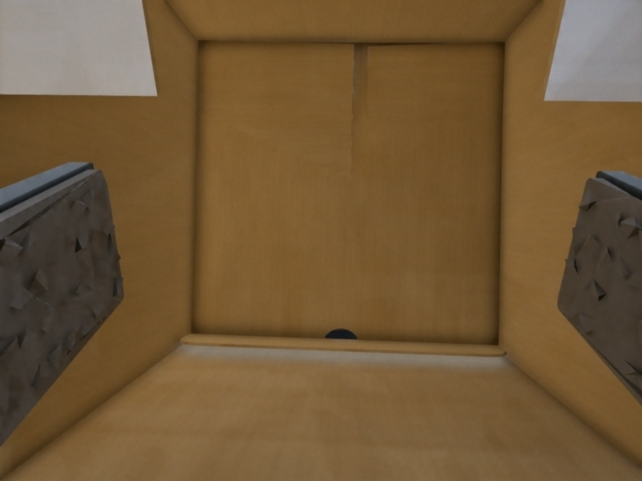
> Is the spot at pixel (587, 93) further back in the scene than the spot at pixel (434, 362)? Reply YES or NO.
NO
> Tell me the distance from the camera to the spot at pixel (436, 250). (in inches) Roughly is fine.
10
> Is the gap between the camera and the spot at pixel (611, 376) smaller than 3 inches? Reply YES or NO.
NO
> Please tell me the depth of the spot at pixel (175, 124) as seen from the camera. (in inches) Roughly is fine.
9
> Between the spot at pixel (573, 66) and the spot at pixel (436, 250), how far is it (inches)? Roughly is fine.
7
